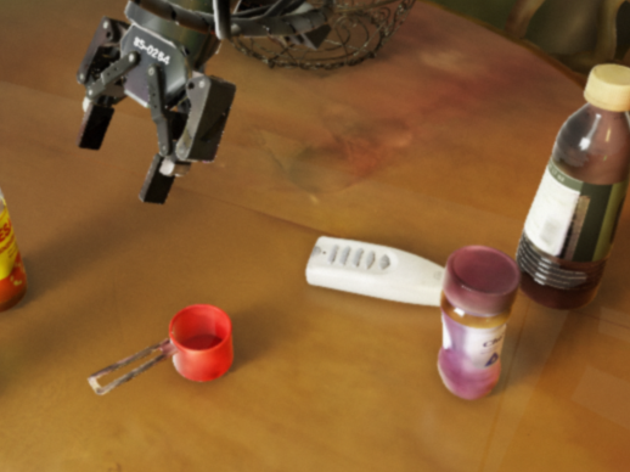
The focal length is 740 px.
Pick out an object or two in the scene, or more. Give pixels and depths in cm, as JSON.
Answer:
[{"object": "dark sauce bottle", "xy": [591, 142], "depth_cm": 57.3}]

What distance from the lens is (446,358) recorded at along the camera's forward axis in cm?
59.1

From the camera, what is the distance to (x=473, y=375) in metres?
0.583

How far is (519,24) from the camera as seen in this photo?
155.0 centimetres

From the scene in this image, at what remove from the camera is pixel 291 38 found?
0.555 metres

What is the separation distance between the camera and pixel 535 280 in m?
0.664
